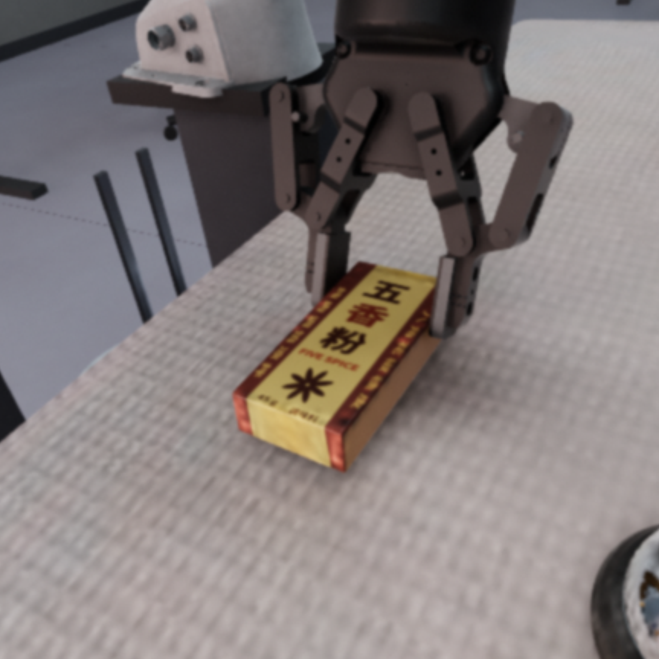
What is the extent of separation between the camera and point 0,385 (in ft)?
1.399

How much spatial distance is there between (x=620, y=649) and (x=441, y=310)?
5.61 inches

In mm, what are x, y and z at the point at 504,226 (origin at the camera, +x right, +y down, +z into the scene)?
(71, -42, 264)

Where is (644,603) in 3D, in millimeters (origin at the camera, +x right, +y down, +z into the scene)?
(91, 79, 189)

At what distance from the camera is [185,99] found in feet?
2.188

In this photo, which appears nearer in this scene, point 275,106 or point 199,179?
point 275,106

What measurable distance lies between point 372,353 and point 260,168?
1.524ft

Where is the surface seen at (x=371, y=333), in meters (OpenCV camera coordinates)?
(0.019, 0.002, 0.287)

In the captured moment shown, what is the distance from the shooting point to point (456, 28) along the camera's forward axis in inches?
9.61

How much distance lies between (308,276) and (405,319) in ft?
0.186

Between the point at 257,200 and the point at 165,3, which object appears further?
the point at 257,200

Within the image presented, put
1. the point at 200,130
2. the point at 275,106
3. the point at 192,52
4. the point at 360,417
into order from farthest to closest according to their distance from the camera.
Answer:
the point at 200,130
the point at 192,52
the point at 275,106
the point at 360,417

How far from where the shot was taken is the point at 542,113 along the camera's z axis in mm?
247

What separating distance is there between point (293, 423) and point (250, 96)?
0.461 meters

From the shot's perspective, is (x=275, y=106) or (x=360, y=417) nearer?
(x=360, y=417)

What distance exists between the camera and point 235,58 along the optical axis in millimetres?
630

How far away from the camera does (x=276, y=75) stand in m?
0.646

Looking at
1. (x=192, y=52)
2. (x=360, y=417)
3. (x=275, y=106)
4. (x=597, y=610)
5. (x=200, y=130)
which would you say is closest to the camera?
(x=597, y=610)

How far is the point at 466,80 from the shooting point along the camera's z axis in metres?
0.261

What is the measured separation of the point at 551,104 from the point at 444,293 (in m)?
0.087

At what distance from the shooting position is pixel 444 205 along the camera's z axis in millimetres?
274

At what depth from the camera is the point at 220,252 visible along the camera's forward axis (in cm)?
80.1

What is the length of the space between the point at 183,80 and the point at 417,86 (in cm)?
46.2
